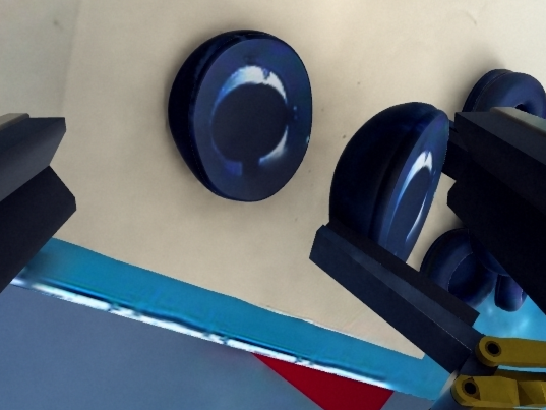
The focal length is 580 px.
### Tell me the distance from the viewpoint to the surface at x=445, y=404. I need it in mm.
200

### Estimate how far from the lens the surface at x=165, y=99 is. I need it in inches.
11.7

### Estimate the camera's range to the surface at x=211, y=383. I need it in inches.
57.6

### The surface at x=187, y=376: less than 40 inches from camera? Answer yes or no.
No

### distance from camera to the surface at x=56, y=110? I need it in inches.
10.5

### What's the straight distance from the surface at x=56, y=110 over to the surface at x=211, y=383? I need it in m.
1.294

